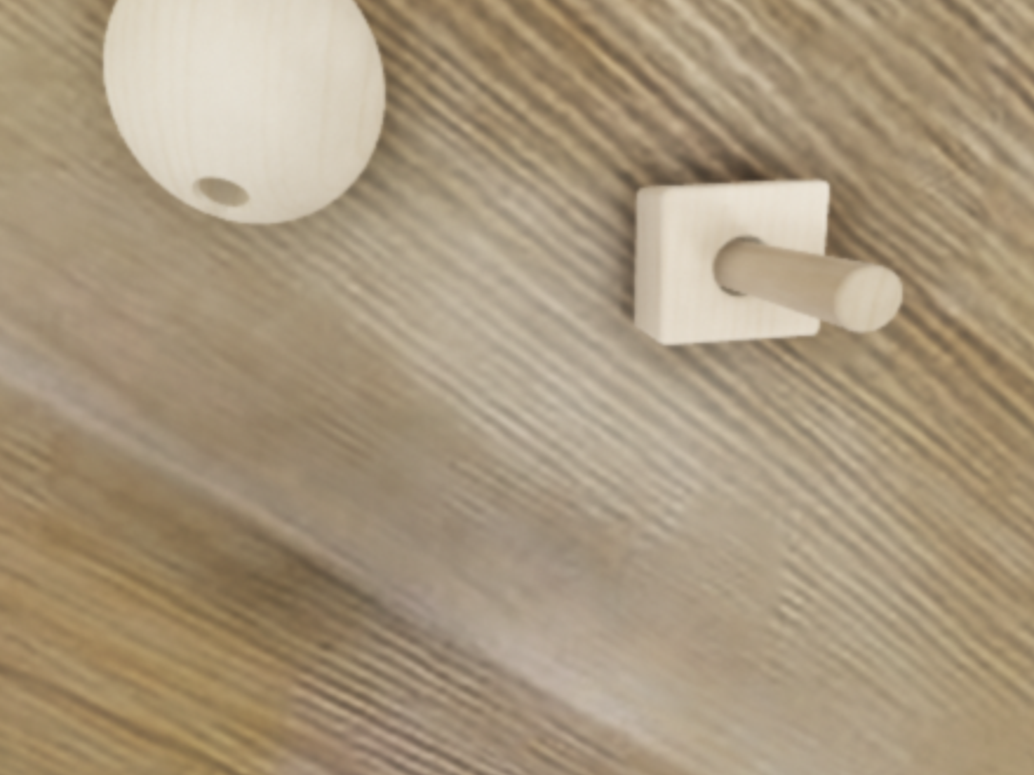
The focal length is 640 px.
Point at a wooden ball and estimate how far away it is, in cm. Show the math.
Pixel: (193, 52)
Edges: (103, 78), (383, 78)
Size in the image = 383 - 103 = 280 px
True size: about 3.8 cm
Depth = focal length * true size / size in the image = 640 * 3.8 / 280 = 8.7 cm
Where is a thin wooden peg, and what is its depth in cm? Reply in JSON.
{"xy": [842, 304], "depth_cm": 8.2}
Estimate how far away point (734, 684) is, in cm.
15.6
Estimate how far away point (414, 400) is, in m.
0.135
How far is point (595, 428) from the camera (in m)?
0.138
